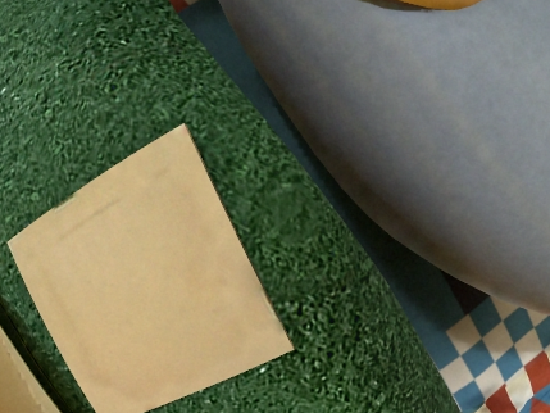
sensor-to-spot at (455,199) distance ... 150 millimetres
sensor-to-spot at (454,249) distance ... 175 millimetres
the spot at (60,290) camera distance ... 108 millimetres
